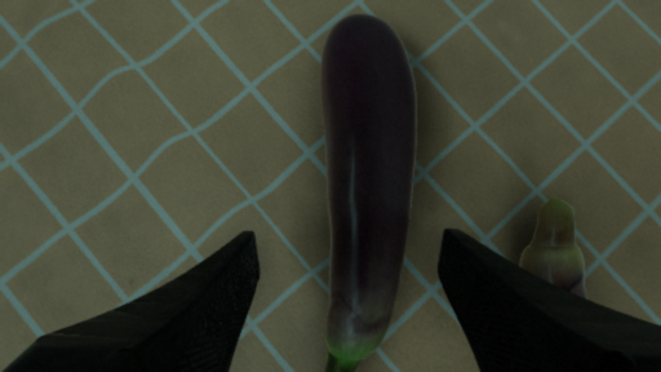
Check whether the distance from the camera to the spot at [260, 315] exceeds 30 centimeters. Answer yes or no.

no

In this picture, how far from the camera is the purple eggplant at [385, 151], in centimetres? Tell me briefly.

The camera sees the purple eggplant at [385, 151] at a depth of 10.9 centimeters.

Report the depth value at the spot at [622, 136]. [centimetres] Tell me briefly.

The range from the camera to the spot at [622, 136] is 15.7 centimeters.

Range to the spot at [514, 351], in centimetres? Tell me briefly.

Seen from the camera, the spot at [514, 351] lies at a depth of 7.1 centimeters.

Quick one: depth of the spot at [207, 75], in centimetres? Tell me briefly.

In this image, the depth of the spot at [207, 75] is roughly 15.2 centimeters.

